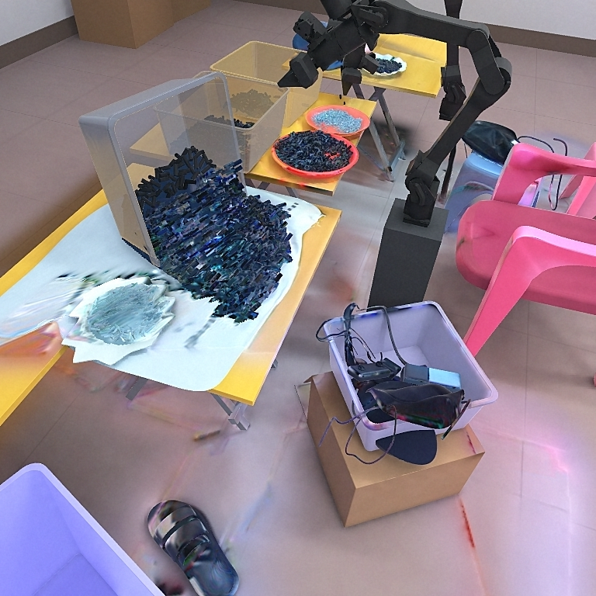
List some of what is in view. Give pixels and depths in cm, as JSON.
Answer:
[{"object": "pink plastic armchair", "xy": [503, 260], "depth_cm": 126.5}, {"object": "white scalloped dish", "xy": [85, 346], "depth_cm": 89.0}]

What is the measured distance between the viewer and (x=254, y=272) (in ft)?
3.451

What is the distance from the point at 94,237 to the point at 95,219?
0.069 m

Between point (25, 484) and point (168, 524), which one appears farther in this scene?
point (168, 524)

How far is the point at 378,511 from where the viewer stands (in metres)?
1.159

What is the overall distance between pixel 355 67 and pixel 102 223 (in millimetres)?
945

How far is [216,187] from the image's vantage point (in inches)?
44.81

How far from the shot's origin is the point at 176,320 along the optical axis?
0.956 metres

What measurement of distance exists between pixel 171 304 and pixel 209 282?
0.310 feet

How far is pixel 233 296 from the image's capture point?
1.008 meters

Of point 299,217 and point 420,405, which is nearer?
point 420,405

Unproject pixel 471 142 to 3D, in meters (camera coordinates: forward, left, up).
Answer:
(1.884, -0.657, 0.589)

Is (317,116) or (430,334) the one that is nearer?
(430,334)

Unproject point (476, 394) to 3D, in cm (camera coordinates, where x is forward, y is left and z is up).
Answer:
(108.5, -38.8, -21.1)

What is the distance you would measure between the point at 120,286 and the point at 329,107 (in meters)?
0.972

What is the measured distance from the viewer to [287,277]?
3.472 ft

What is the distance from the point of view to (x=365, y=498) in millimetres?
1075

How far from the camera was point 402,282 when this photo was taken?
130.2 cm
